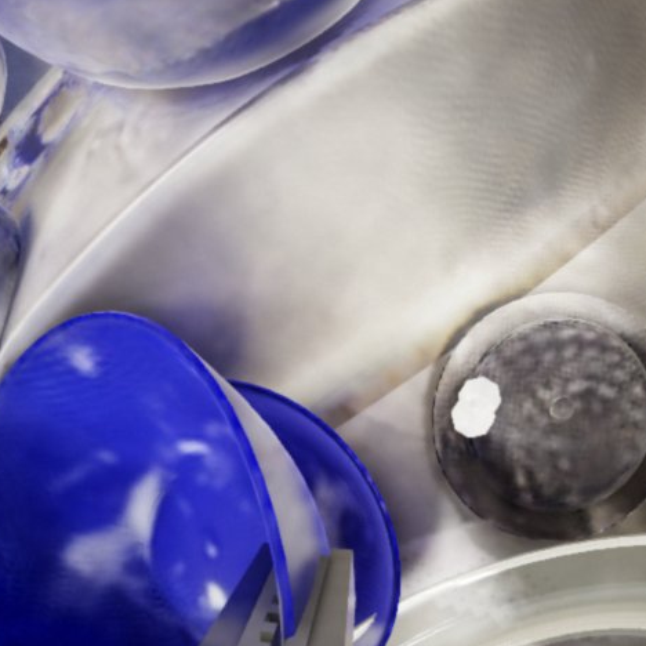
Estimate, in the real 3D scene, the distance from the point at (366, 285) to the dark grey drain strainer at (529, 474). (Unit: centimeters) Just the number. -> 7.9
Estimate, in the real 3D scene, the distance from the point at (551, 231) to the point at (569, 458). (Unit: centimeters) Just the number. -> 8.6
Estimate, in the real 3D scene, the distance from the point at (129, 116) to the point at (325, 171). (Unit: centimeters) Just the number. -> 5.9
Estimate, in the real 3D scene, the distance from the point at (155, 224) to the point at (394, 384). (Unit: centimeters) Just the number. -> 10.7
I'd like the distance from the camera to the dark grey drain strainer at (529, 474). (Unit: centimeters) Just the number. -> 12.0
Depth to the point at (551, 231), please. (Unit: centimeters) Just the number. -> 14.7
